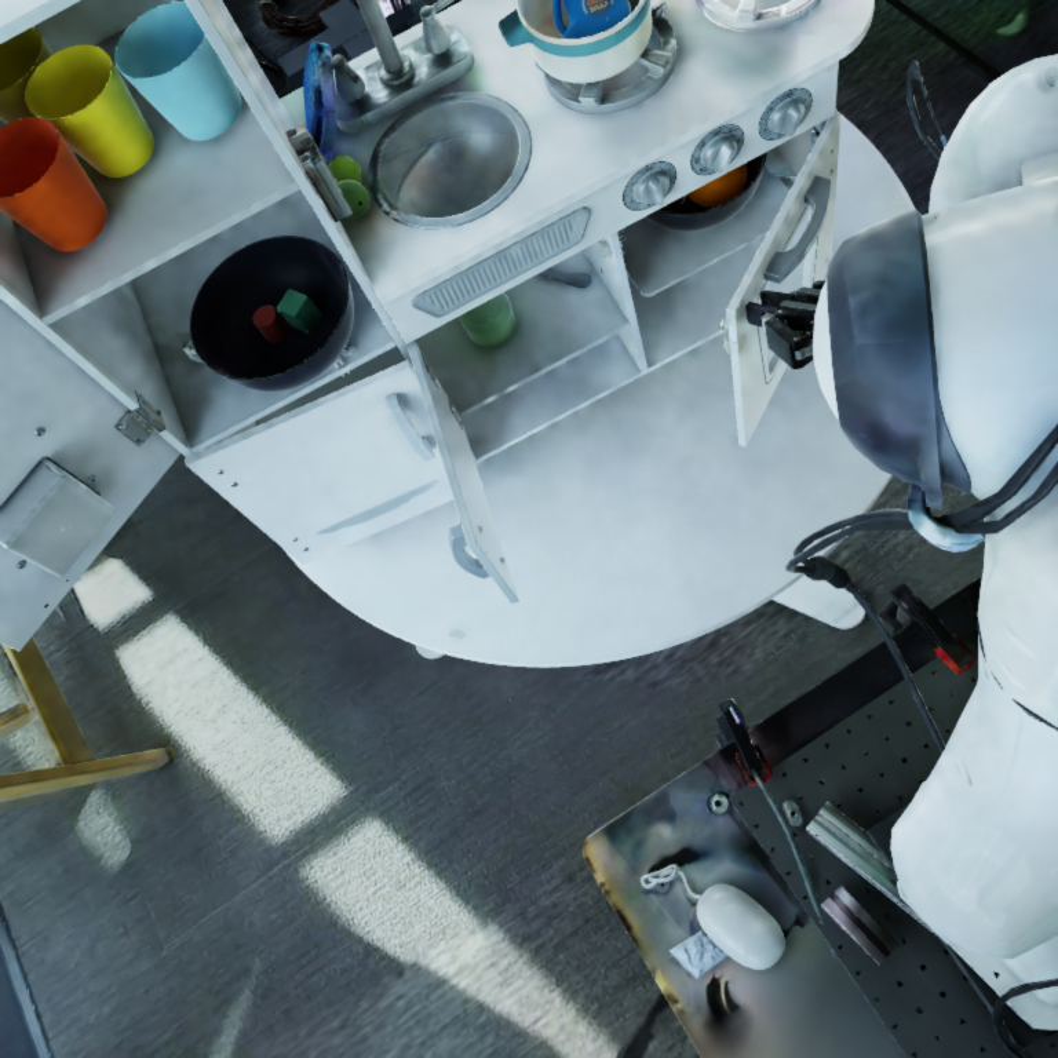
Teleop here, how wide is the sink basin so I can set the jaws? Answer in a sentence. In reality, the sink basin is 167 millimetres wide.
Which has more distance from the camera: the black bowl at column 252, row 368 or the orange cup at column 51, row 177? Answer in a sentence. Of the orange cup at column 51, row 177 and the black bowl at column 252, row 368, the one with the larger depth is the black bowl.
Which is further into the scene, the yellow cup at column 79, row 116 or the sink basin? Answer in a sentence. Comparing the sink basin and the yellow cup at column 79, row 116, the more distant object is the sink basin.
